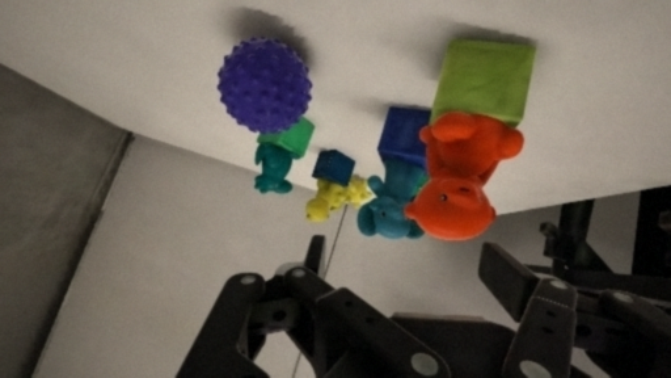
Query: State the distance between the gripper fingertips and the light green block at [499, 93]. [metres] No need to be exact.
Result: about 0.12 metres
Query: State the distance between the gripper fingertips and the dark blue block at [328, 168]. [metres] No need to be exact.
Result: about 0.34 metres
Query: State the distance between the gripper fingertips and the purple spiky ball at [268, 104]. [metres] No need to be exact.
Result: about 0.15 metres
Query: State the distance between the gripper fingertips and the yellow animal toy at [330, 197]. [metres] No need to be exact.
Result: about 0.35 metres
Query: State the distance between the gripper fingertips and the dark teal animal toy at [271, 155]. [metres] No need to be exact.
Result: about 0.26 metres
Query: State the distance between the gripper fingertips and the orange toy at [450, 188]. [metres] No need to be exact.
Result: about 0.05 metres
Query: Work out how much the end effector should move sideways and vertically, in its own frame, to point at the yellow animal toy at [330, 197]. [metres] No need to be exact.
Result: left: 0.06 metres, down: 0.07 metres
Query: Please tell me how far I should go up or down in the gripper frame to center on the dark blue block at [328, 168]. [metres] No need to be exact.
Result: down: 0.02 metres
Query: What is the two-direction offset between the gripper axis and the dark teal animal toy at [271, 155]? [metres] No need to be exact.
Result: left: 0.13 metres, up: 0.02 metres
